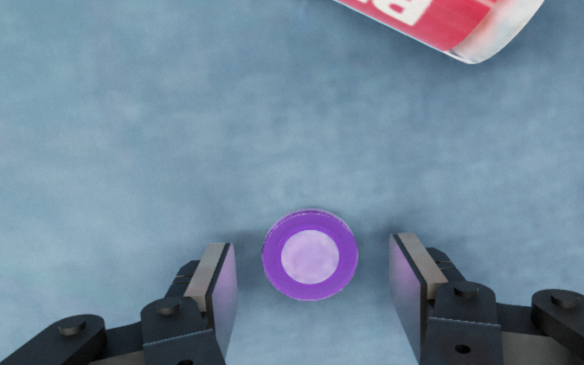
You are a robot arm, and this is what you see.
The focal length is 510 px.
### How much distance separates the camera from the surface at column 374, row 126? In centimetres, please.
15.5 centimetres

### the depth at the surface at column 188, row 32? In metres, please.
0.149 metres

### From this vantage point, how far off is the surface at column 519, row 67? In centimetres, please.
15.1 centimetres

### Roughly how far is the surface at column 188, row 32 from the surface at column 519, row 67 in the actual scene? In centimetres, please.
9.8 centimetres

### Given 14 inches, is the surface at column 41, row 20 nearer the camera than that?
yes

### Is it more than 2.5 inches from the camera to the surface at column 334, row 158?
yes

